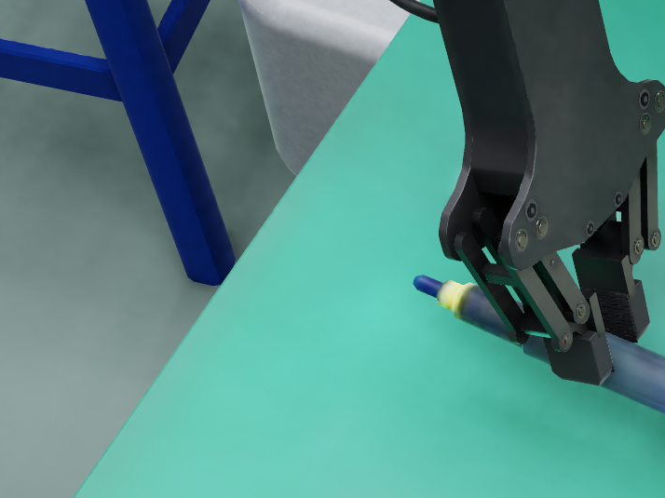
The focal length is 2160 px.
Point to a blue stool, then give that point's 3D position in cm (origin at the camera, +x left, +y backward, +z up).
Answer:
(142, 45), at (13.1, -149.3, 14.1)

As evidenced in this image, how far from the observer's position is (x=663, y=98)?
65.3 cm

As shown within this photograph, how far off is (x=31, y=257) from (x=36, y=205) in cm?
5.1

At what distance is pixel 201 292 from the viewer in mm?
1666

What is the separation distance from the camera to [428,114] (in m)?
0.784

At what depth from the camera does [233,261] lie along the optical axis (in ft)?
5.494

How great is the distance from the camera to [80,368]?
1641mm

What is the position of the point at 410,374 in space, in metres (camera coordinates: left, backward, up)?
(-0.026, -0.721, -0.042)

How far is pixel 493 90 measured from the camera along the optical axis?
0.605m

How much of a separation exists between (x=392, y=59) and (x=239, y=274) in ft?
0.351

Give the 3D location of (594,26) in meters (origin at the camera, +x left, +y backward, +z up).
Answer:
(-0.075, -0.620, 0.064)

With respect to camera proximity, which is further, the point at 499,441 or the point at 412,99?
the point at 412,99

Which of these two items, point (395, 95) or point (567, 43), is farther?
point (395, 95)

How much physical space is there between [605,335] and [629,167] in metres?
0.051

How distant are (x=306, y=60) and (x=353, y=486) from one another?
81.7 cm

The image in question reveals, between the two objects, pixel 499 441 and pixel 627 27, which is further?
pixel 627 27

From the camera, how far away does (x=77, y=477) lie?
1.585 metres

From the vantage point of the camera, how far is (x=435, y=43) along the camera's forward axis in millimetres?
803
